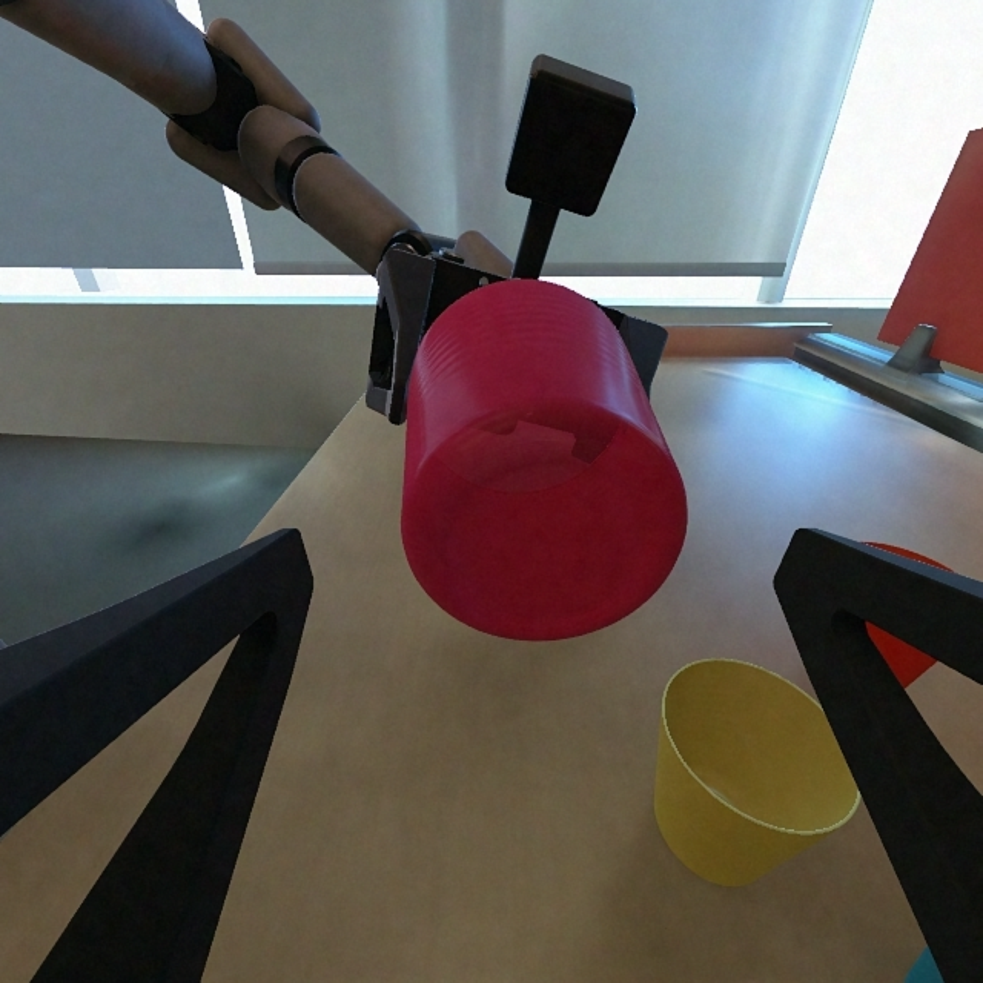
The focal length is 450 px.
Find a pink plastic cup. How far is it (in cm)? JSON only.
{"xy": [526, 452], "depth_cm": 7.4}
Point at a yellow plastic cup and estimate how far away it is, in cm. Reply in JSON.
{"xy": [754, 731], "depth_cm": 23.9}
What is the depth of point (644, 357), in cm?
17.5
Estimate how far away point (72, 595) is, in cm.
143.1
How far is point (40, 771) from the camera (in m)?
0.036
